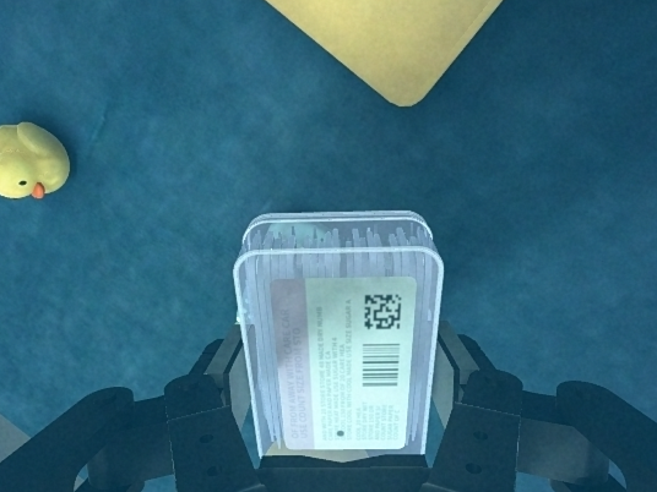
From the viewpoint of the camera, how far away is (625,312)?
17.4cm

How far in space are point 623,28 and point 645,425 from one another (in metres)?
0.11

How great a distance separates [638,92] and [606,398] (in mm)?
98

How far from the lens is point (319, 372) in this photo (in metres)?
0.14

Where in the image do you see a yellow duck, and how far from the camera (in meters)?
[15,164], 0.202 meters

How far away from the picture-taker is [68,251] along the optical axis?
26.4cm

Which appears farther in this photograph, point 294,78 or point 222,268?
point 222,268

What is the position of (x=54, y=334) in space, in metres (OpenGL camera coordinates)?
(-0.196, -0.063, -0.313)

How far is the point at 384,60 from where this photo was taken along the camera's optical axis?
0.430 feet

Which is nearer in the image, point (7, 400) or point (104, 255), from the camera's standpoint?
point (104, 255)

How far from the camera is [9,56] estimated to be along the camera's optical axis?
0.21 metres

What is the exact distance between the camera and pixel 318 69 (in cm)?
16.7

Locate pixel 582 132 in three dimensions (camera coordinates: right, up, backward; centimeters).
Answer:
(8.5, 3.8, -15.0)

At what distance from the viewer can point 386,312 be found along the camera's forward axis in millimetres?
127

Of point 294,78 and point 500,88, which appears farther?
point 294,78

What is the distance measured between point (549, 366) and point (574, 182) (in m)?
0.09

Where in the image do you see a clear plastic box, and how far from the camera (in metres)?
(372, 312), 0.127 metres

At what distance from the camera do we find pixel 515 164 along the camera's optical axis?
16.1 centimetres

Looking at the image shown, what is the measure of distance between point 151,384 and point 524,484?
0.780 ft
